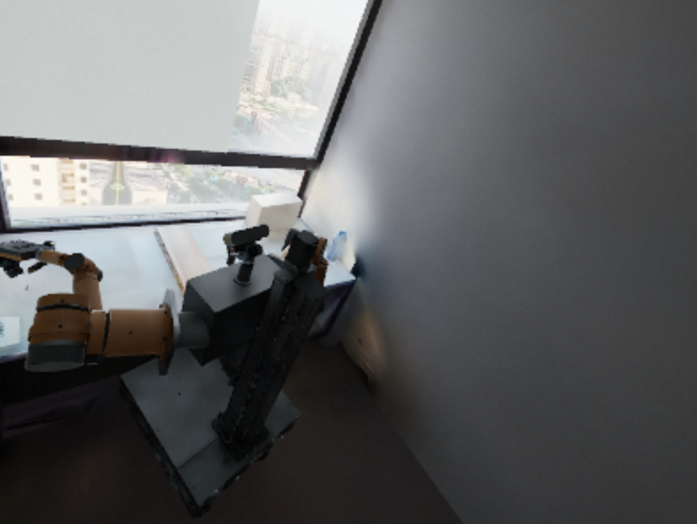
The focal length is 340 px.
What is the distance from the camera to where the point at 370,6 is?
1.847 metres

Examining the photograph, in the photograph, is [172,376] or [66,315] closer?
[66,315]

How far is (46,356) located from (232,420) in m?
0.726

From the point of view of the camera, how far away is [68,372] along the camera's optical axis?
4.831 ft

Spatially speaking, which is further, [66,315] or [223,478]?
[223,478]

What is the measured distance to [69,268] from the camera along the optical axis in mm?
1113

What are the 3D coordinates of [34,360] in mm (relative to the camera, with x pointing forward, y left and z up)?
(727, 774, -236)

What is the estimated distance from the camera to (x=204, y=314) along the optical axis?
3.322 ft

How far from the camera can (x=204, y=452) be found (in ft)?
4.234

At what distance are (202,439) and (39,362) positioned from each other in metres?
0.759

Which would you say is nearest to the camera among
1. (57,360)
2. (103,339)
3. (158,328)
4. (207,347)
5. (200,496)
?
(57,360)

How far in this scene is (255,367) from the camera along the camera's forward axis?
113.8 centimetres

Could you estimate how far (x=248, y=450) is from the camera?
4.456 ft

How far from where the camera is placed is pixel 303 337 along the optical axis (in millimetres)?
1064

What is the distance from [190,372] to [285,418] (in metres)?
0.476

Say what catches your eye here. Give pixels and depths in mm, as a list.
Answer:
- light wooden board [179,252]: 1716 mm
- large white box [271,211]: 2182 mm

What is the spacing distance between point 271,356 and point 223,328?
179 millimetres

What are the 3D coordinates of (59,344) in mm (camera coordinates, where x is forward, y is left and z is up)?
(757, 738, -204)
